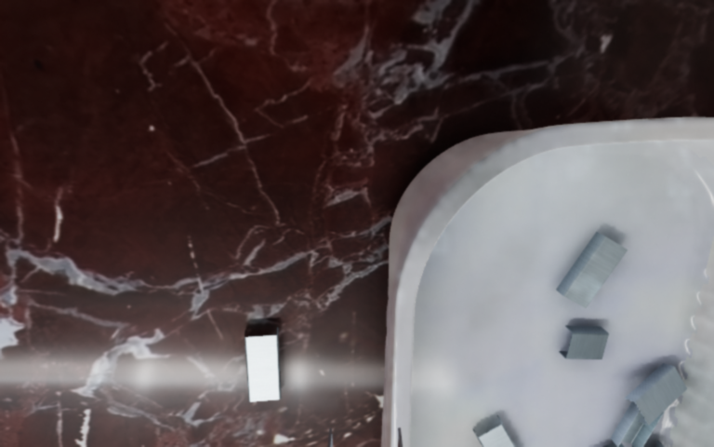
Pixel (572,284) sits 21.2 cm from the camera.
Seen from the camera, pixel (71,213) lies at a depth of 18.5 cm.
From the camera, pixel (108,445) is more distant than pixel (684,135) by 7.8 cm.
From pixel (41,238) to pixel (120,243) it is 2.7 cm.
